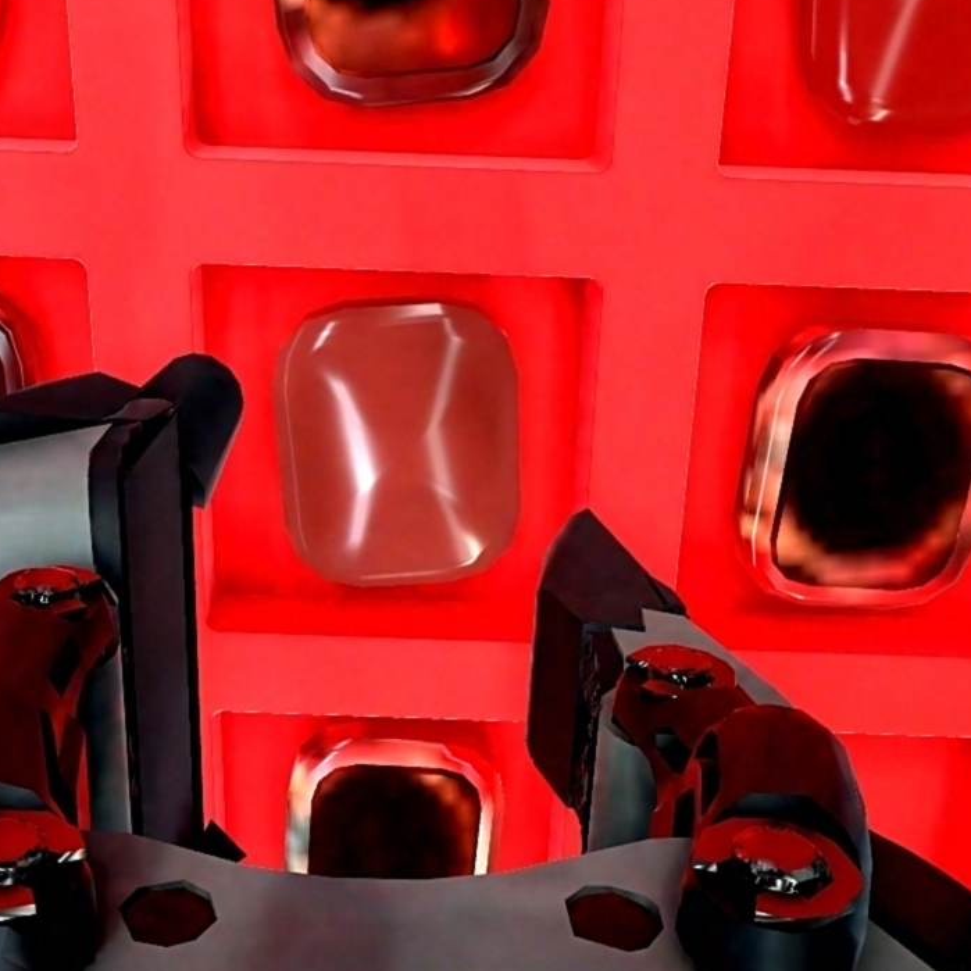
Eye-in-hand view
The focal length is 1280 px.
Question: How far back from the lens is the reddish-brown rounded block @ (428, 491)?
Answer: 6.8 inches

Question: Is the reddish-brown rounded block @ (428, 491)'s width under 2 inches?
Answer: yes

